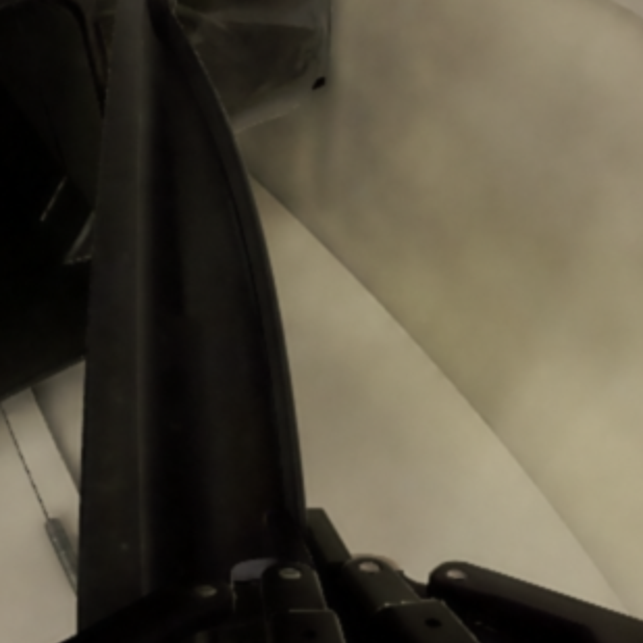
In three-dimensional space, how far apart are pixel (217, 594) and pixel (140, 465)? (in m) About 0.047m apart.
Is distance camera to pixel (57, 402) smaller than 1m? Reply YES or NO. YES
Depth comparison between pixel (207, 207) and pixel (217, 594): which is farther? Pixel (207, 207), I'd say.
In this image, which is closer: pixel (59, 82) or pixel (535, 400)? Pixel (59, 82) is closer.
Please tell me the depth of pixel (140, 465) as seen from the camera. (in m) About 0.140m.
